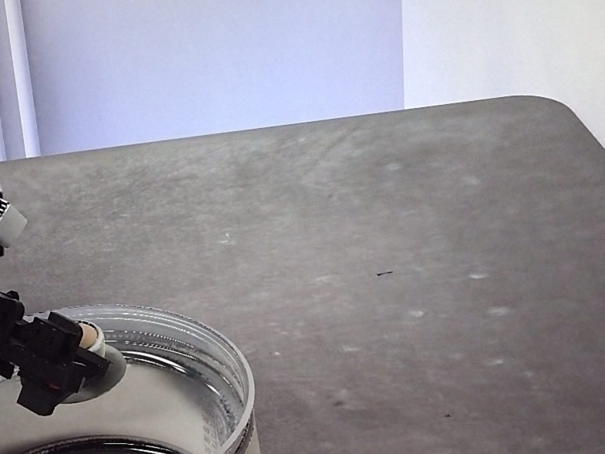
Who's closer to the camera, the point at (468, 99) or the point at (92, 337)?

Should be the point at (92, 337).

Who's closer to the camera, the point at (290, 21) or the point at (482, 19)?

Should be the point at (482, 19).

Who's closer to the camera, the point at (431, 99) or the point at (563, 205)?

Should be the point at (563, 205).

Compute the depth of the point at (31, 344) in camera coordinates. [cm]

It's roughly 107 cm from the lens.

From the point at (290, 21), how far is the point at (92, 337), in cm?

Roughly 147 cm.

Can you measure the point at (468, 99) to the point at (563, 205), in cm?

~62 cm

